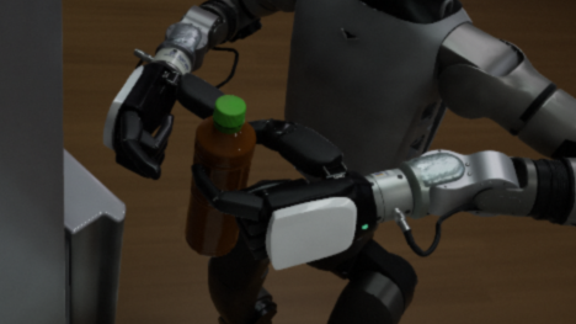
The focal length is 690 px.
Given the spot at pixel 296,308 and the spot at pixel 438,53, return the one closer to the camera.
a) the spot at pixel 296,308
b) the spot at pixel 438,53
b) the spot at pixel 438,53
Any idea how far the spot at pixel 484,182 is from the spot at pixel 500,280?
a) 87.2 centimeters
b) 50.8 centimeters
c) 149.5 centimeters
c) 149.5 centimeters
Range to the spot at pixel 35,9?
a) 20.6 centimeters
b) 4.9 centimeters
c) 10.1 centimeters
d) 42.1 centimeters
d) 42.1 centimeters
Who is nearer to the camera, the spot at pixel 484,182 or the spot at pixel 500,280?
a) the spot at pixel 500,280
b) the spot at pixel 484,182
b) the spot at pixel 484,182
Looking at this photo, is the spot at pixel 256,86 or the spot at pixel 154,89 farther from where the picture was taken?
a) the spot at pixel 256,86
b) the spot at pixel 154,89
a) the spot at pixel 256,86
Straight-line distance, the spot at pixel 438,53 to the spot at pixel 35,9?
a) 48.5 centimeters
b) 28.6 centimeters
a) 48.5 centimeters
